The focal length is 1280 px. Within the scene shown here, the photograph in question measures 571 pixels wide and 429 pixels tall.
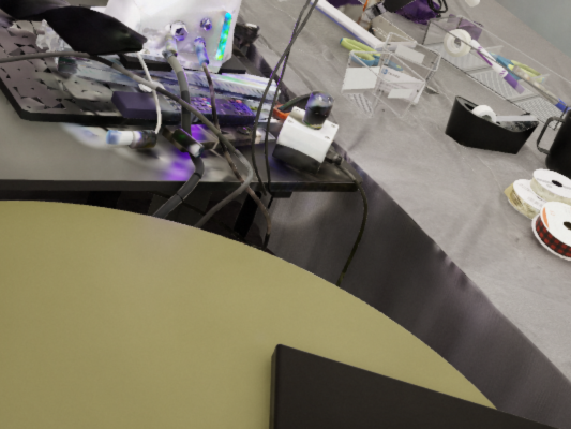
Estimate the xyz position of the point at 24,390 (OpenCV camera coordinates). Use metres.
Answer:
(-0.257, 0.174, 1.268)

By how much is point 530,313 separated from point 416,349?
0.220 meters

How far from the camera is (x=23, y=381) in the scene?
1279 mm

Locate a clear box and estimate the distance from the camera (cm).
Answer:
(375, 76), 205.7 cm

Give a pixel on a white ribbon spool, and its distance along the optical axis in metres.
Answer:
(517, 198), 1.994 metres

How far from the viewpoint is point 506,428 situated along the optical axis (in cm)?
146.5

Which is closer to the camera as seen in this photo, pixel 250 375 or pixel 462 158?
pixel 250 375

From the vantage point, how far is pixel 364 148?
1.993m

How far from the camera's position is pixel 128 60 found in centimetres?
179.8

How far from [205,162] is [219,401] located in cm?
48.5

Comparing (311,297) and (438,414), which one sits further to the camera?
(311,297)

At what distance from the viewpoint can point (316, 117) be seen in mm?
1834

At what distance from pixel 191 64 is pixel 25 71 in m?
0.239

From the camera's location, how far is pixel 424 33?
256.4cm

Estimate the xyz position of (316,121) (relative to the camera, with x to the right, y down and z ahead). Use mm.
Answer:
(45, -133, 1838)

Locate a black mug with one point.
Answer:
(564,158)

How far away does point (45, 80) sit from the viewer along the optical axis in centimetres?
176.6

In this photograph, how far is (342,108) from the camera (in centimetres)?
209.0

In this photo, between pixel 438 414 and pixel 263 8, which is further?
pixel 263 8

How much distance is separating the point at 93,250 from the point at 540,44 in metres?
1.541
